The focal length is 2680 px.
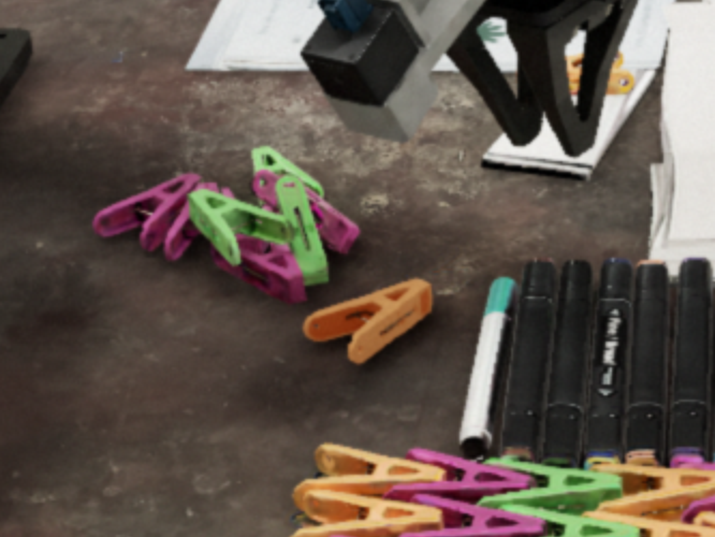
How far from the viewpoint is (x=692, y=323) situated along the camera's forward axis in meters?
1.078

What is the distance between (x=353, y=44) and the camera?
3.192ft

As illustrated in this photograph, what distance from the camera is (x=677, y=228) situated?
3.787ft

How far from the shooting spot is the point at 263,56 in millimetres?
1368

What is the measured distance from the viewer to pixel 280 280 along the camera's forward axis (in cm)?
114.6

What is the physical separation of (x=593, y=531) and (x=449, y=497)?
5.9cm

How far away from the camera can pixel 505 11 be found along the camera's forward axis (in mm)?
1019

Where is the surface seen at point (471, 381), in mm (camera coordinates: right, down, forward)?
(45, 45, 1064)

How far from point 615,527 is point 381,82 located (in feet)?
0.598

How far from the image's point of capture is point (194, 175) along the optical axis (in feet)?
4.045

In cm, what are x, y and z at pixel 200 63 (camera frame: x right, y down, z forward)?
(-8.0, -10.5, 137.3)

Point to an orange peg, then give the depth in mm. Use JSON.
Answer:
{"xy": [346, 465], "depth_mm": 1022}

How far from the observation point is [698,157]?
3.976 feet

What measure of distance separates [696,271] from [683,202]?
0.067m
